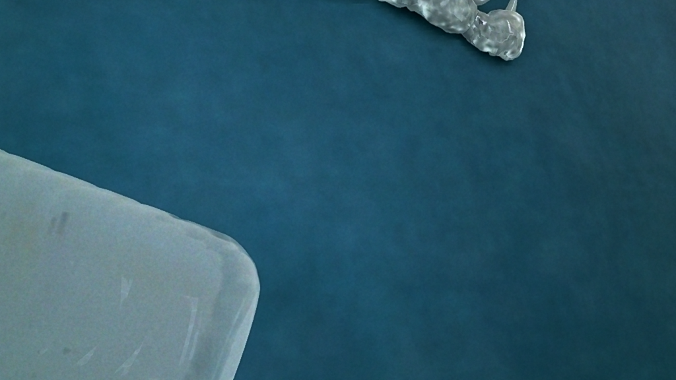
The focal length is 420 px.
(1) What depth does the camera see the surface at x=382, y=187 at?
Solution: The camera is 18.3 cm from the surface at x=382, y=187.
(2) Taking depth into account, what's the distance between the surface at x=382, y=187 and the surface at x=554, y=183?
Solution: About 9.9 cm apart.
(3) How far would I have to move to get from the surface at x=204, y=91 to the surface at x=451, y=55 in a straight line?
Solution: I get 12.7 cm.
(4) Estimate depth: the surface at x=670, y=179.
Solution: The surface at x=670, y=179 sits about 25.0 cm away.
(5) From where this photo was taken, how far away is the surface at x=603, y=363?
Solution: Somewhere near 19.4 cm.
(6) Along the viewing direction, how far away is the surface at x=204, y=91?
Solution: Roughly 16.9 cm.
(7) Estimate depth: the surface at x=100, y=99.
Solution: Its depth is about 15.4 cm.
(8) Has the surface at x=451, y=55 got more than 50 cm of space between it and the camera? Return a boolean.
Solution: false
